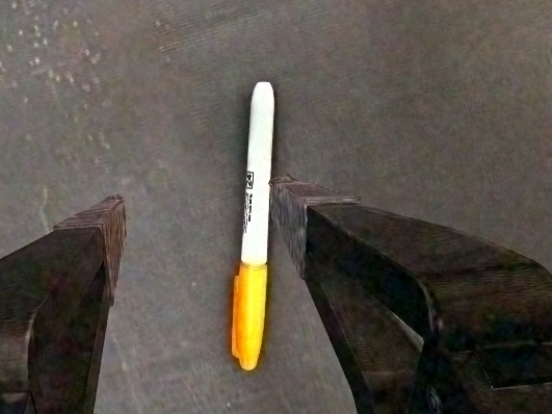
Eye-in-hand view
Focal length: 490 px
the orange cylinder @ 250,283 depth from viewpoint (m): 0.241
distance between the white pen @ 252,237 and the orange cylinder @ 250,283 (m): 0.022
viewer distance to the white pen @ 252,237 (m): 0.239
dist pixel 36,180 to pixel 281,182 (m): 0.151
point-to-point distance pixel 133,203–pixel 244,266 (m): 0.064
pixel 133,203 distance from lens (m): 0.242
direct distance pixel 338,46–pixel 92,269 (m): 0.178
